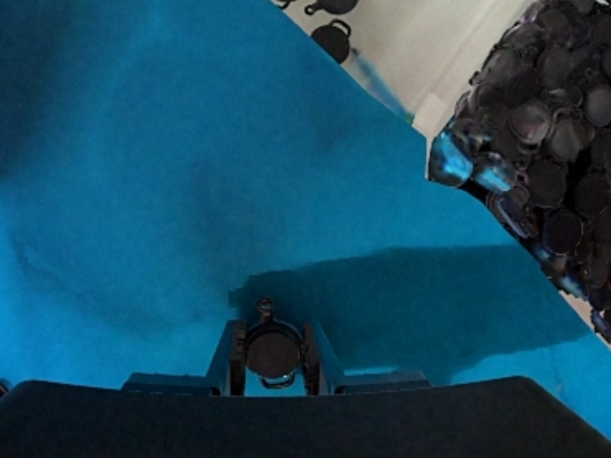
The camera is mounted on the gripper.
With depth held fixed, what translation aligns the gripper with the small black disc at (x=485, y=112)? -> Translate 106 millimetres to the right and 98 millimetres up.
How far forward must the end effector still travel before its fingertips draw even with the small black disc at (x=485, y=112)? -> Approx. 38 millimetres.
